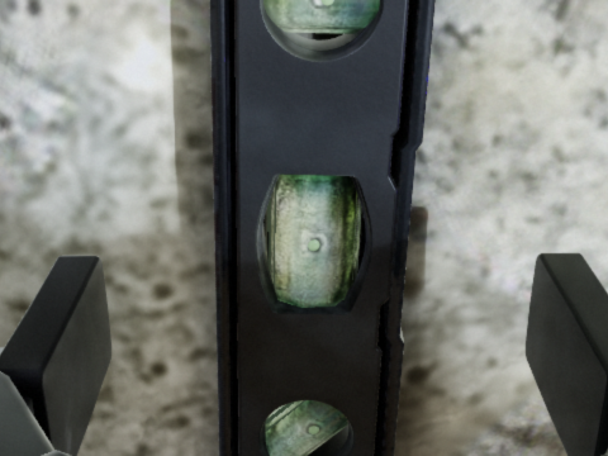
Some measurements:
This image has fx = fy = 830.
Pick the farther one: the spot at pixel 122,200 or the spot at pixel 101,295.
spot at pixel 122,200
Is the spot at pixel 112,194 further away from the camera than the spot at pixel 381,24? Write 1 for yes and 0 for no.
1
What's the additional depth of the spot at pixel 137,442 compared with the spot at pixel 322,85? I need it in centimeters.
5.3
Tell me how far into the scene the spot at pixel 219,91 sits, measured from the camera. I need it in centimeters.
14.8
